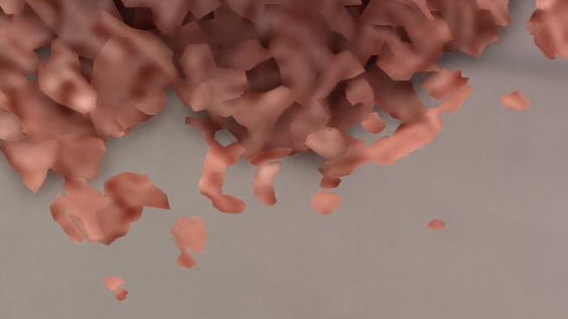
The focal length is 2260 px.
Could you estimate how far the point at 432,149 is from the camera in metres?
0.517

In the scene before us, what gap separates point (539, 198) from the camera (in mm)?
512

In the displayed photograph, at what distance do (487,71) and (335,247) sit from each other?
59mm

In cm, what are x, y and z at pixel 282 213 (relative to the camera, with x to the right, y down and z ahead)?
(0.0, 1.2, 50.8)

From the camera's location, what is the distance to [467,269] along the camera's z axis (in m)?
0.502

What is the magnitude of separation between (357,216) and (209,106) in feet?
0.139

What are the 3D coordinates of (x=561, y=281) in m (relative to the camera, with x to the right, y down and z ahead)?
(0.062, 0.027, 0.502)

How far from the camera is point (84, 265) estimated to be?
0.499 metres

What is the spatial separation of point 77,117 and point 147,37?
1.01 inches

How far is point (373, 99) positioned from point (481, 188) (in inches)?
1.31

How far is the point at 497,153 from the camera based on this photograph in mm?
518

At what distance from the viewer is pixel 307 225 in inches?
19.93

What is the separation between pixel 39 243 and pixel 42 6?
0.196ft

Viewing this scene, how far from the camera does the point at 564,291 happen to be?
0.500 metres

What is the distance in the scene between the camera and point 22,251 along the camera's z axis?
1.642 ft

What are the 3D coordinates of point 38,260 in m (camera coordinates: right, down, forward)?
(-0.054, 0.022, 0.499)

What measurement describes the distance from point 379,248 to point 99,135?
6.9cm

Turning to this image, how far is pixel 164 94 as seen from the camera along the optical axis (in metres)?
0.519
